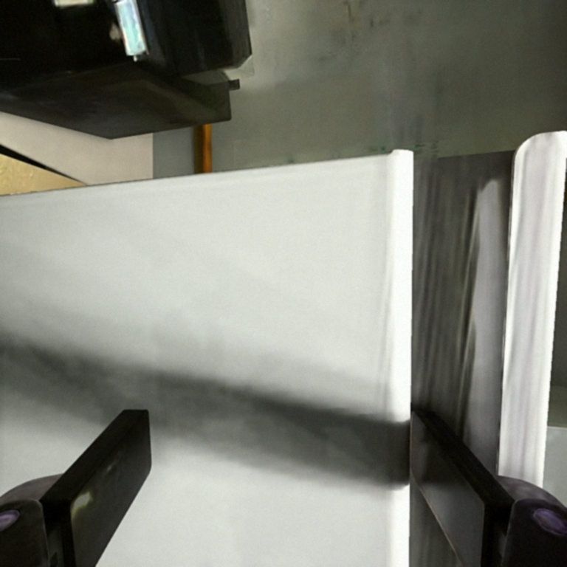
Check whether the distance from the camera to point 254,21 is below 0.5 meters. no
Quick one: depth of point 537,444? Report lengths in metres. 0.083 meters
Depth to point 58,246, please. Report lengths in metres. 0.116 meters
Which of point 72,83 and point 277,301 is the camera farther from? point 72,83
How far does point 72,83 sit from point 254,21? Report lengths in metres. 0.826 meters
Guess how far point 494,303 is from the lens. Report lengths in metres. 0.094 meters
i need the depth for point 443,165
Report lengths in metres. 0.093 meters
